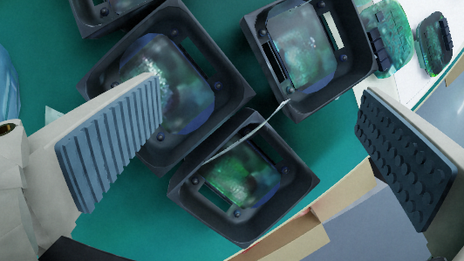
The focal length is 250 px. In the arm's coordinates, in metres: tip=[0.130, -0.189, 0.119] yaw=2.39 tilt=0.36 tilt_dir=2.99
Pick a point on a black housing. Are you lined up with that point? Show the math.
Black housing: at (180, 84)
Where the gripper would land: (226, 78)
Gap right in the picture ≈ -0.035 m
Gap up in the picture ≈ -0.005 m
Picture right, in the arm's axes = (cos(yaw), sin(yaw)) = (cos(2.39), sin(2.39)) = (-0.731, 0.683)
Picture up, in the arm's axes = (-sin(yaw), cos(yaw)) = (-0.683, -0.731)
Move = gap right × picture right + gap up × picture up = -0.035 × (-0.731, 0.683) + (-0.005) × (-0.683, -0.731) = (0.029, -0.020) m
New position = tip + move = (0.130, -0.189) + (0.029, -0.020) = (0.159, -0.209) m
Length of the move = √(0.029² + (-0.020)²) = 0.035 m
Lined up (within 0.02 m)? 0.035 ≥ 0.02, so no
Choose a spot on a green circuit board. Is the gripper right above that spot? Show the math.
Green circuit board: at (436, 43)
Where the gripper would land: (226, 78)
Gap right in the picture ≈ 0.279 m
Gap up in the picture ≈ 0.063 m
Picture right, in the arm's axes = (cos(yaw), sin(yaw)) = (cos(2.39), sin(2.39)) = (-0.731, 0.683)
Picture up, in the arm's axes = (-sin(yaw), cos(yaw)) = (-0.683, -0.731)
Move = gap right × picture right + gap up × picture up = 0.279 × (-0.731, 0.683) + 0.063 × (-0.683, -0.731) = (-0.247, 0.145) m
New position = tip + move = (0.130, -0.189) + (-0.247, 0.145) = (-0.117, -0.044) m
Length of the move = √((-0.247)² + 0.145²) = 0.286 m
Lined up (within 0.02 m)? 0.286 ≥ 0.02, so no
